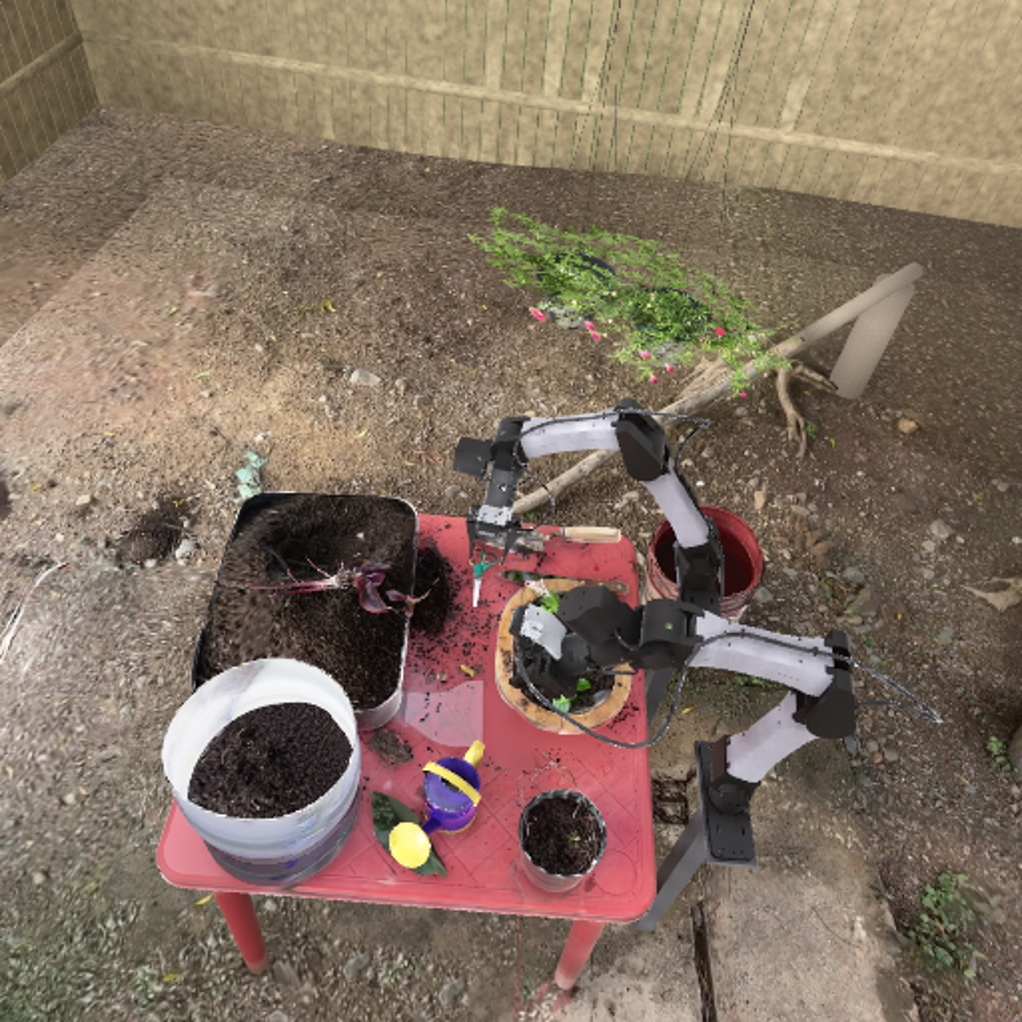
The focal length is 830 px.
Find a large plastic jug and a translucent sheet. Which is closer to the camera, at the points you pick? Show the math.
Large plastic jug: at (280, 821), depth ≈ 105.5 cm
Translucent sheet: at (454, 709), depth ≈ 147.9 cm
Comparison: 105.5 < 147.9
Answer: large plastic jug
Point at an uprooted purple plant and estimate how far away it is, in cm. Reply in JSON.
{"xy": [368, 577], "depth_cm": 146.9}
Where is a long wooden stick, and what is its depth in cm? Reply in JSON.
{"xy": [589, 462], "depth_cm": 273.2}
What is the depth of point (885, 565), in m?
2.731
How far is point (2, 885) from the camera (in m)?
1.887
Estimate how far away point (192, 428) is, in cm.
291.6
